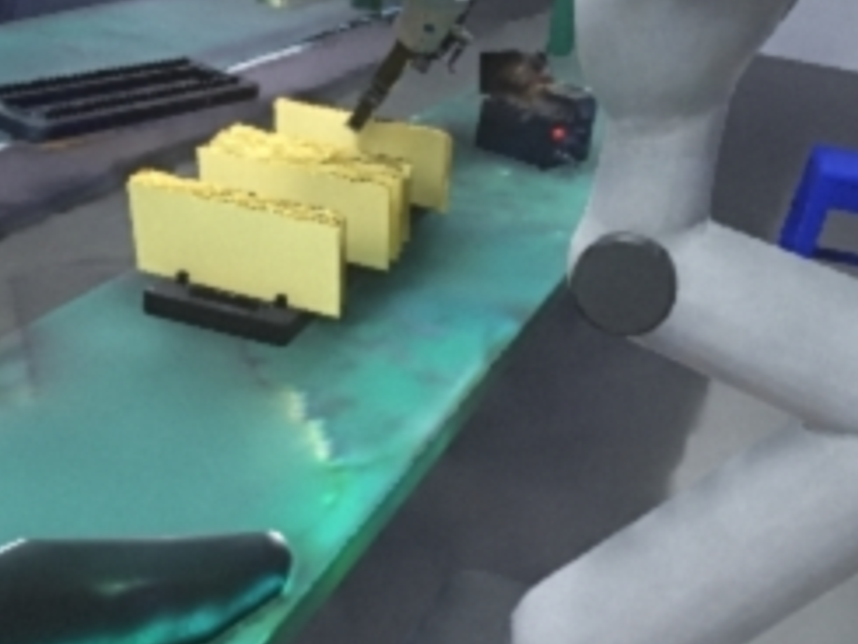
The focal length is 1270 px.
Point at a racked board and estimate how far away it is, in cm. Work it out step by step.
Location: (274, 250)
Edge pixels: (133, 222), (339, 270)
Apparent span = sqrt((339 - 133)^2 + (270 - 222)^2) = 212 px
Real span: about 21.6 cm
Depth = focal length * real span / apparent span = 1270 * 21.6 / 212 = 129.4 cm
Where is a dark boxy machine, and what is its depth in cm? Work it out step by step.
Location: (534, 117)
Edge pixels: (535, 164), (540, 49)
Apparent span = sqrt((540 - 535)^2 + (164 - 49)^2) = 115 px
Real span: about 18.1 cm
Depth = focal length * real span / apparent span = 1270 * 18.1 / 115 = 199.9 cm
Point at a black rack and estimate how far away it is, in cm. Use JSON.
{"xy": [12, 103], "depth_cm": 178.8}
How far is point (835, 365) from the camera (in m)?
1.19
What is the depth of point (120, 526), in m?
0.91
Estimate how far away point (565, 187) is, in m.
1.84
